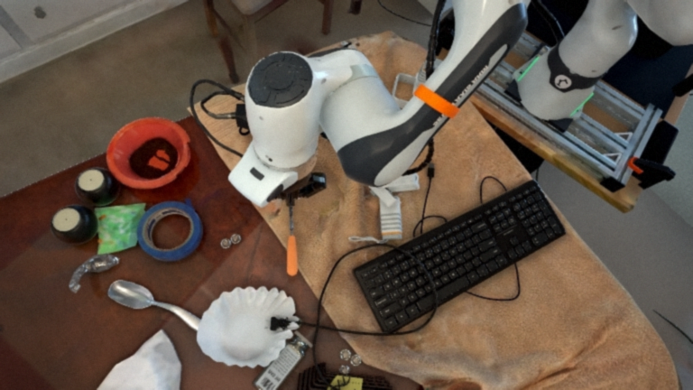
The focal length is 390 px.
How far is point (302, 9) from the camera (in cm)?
199.1
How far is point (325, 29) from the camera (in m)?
1.917
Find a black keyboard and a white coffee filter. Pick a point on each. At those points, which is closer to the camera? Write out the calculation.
Black keyboard: pixel (490, 227), depth ≈ 80.0 cm
White coffee filter: pixel (232, 343), depth ≈ 67.9 cm
Depths: 67.9 < 80.0
Answer: white coffee filter
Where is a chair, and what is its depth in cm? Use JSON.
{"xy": [245, 13], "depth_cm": 139.6}
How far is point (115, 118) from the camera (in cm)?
165.1
